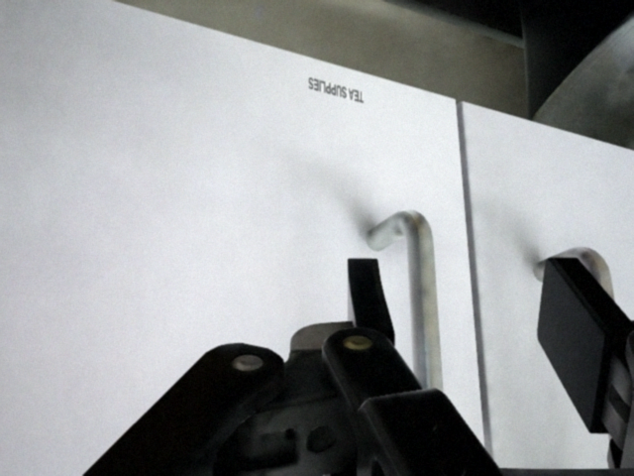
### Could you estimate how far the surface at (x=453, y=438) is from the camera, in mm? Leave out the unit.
90

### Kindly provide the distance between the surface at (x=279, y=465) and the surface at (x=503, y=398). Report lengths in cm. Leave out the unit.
18.6

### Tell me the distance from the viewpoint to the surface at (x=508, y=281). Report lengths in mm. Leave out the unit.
305

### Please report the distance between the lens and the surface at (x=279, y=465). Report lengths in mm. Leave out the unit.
117

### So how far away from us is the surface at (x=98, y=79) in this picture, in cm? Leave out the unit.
25.0

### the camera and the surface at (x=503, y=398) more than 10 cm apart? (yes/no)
yes

